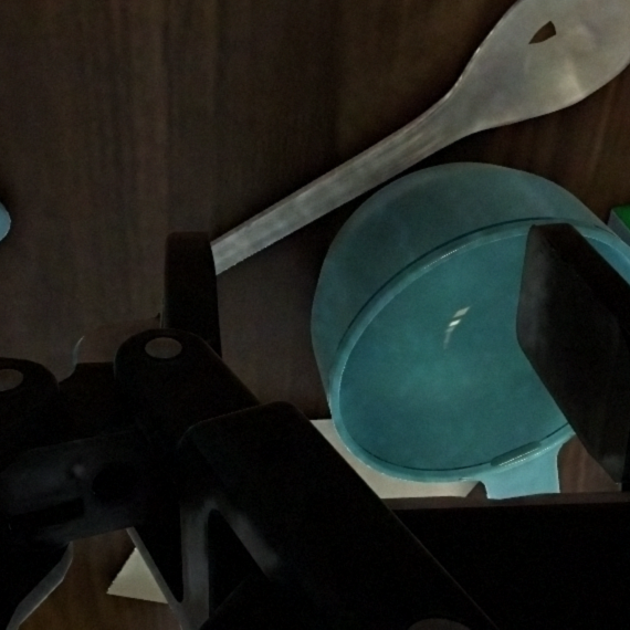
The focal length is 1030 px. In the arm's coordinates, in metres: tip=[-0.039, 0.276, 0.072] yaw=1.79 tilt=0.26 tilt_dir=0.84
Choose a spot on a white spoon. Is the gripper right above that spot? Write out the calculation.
White spoon: pixel (604, 52)
Where the gripper would land: (224, 4)
Gap right in the picture ~ 0.104 m
Gap up in the picture ~ -0.018 m
Picture right, in the arm's axes = (cos(yaw), sin(yaw)) = (cos(1.79), sin(1.79)) = (-0.217, 0.976)
Picture up, in the arm's axes = (-sin(yaw), cos(yaw)) = (-0.976, -0.217)
Move = gap right * picture right + gap up * picture up = 0.104 * (-0.217, 0.976) + (-0.018) * (-0.976, -0.217) = (-0.005, 0.105) m
New position = tip + move = (-0.039, 0.276) + (-0.005, 0.105) = (-0.044, 0.381) m
Distance to move = sqrt((-0.005)**2 + 0.105**2) = 0.105 m
Lined up (within 0.02 m)? 0.105 >= 0.02, so no
